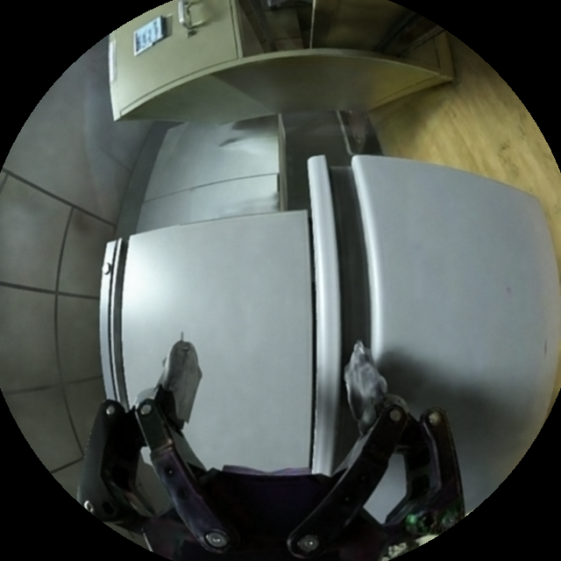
(1) On which side, left or right, of the fingers is the spot at pixel [236, 323]?
Solution: left
(2) The spot at pixel [265, 415] relative to the end effector axis, up/down, as seen from the wrist camera? No need to be exact.
Solution: down: 13 centimeters
(3) if the hand moves 5 centimeters straight ahead, does it still fall short of the spot at pixel [236, 323]
Return a boolean.
Solution: true
(4) How much should the hand move in the plane perpendicular to the gripper's axis to point right at the spot at pixel [213, 378]? No need to be exact.
Solution: left: 7 centimeters / down: 11 centimeters
(5) If we only count the gripper's forward direction, how far is the spot at pixel [213, 378] from the fingertips? No need to be exact.
Solution: 4 centimeters
(6) Is the gripper more to the left than the spot at pixel [265, 415] is? Return a boolean.
Solution: false
